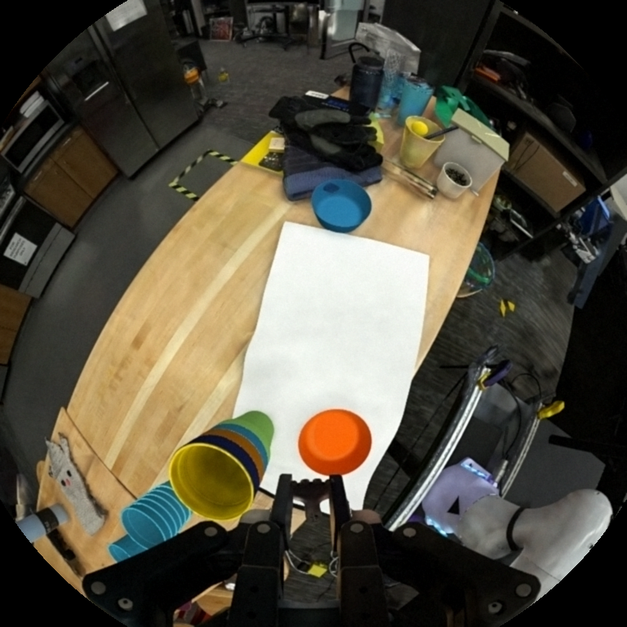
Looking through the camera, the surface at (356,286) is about 459 mm away.
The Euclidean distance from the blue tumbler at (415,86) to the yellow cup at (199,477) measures 880 mm.
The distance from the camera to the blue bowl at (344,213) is 491 mm.
